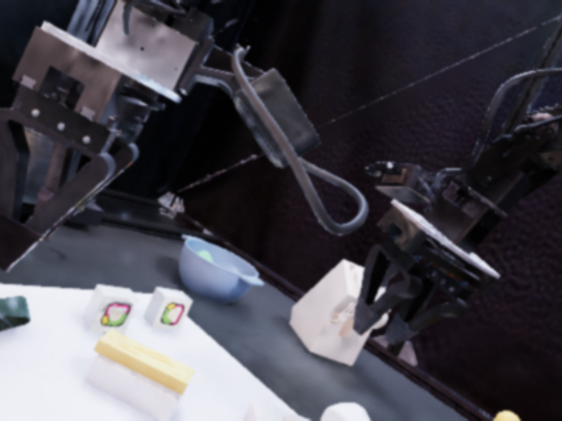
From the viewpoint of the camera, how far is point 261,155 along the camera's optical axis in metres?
1.023

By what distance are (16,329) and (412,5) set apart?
2.755ft

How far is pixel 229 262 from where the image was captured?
0.766 meters

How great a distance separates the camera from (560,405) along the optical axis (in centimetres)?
67.9

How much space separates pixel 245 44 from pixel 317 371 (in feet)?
2.401

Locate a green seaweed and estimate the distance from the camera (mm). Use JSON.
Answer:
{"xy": [16, 315], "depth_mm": 359}

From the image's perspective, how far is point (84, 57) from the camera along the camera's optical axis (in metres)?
0.183

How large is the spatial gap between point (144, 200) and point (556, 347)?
0.793m

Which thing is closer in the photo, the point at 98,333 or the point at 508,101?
the point at 98,333

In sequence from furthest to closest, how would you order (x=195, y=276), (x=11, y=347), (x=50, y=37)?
(x=195, y=276)
(x=11, y=347)
(x=50, y=37)

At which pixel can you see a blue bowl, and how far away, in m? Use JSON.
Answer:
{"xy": [227, 283], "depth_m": 0.659}

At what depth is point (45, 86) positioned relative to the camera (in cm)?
18.8

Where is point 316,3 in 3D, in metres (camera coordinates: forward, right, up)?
(1.017, 0.074, 0.436)

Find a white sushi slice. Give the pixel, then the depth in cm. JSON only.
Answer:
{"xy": [159, 315], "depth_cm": 49.3}

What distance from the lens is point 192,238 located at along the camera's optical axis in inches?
28.98

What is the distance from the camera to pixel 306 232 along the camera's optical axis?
0.934 metres

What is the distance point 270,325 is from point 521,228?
407 mm

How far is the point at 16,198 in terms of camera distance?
0.220 m

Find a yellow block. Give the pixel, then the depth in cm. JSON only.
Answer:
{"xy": [123, 361], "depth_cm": 35.7}

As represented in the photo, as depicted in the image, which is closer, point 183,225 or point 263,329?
point 263,329

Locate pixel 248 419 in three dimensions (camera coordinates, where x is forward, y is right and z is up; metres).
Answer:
(0.399, -0.027, -0.173)
